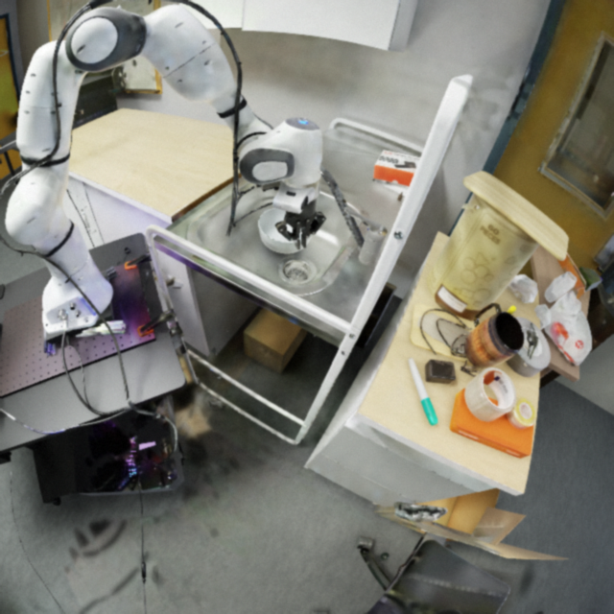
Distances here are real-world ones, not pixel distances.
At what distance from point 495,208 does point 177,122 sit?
55.57 inches

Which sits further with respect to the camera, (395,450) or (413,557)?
(413,557)

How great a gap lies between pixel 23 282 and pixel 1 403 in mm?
439

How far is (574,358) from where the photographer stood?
0.682 metres

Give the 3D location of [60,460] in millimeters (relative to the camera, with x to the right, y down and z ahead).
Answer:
(-1092, 684, 927)

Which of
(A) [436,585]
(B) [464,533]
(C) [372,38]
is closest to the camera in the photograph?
(A) [436,585]

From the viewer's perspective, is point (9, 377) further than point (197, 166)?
No

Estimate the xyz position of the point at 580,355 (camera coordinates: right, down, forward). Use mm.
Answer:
(843, 149, 669)

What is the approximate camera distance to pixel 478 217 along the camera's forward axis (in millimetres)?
511

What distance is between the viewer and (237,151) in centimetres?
57.6

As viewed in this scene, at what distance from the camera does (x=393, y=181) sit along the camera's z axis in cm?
97.9

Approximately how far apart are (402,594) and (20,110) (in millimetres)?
1434

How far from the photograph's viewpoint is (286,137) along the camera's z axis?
0.524 metres

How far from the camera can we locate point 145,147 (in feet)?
3.308

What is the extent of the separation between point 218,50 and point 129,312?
25.59 inches

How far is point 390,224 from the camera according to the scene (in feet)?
2.852

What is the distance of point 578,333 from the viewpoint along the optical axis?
671 millimetres
